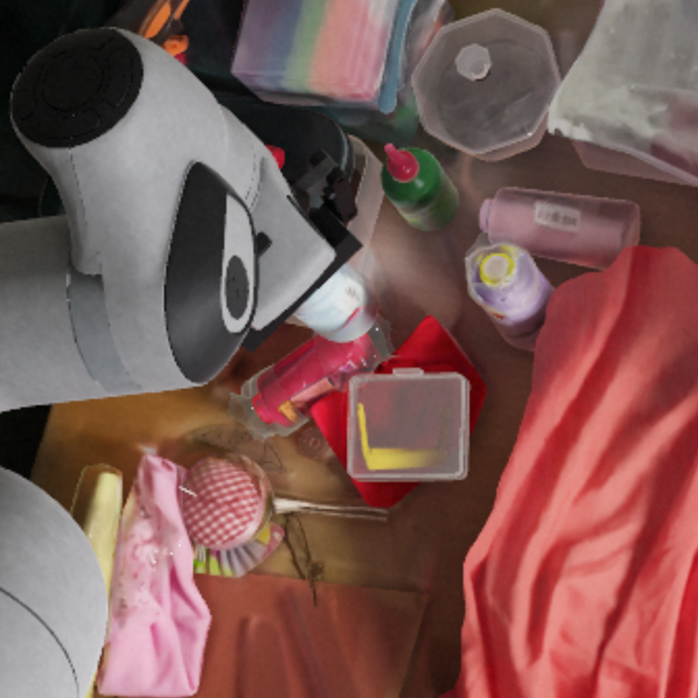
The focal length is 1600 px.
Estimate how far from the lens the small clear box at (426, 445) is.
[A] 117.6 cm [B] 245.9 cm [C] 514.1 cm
[A] 117.6 cm
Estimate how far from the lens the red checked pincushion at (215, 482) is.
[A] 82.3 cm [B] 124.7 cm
[B] 124.7 cm
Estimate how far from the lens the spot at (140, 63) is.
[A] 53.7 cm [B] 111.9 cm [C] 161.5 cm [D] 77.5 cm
[D] 77.5 cm
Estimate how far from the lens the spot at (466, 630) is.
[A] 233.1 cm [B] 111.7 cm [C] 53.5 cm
[B] 111.7 cm
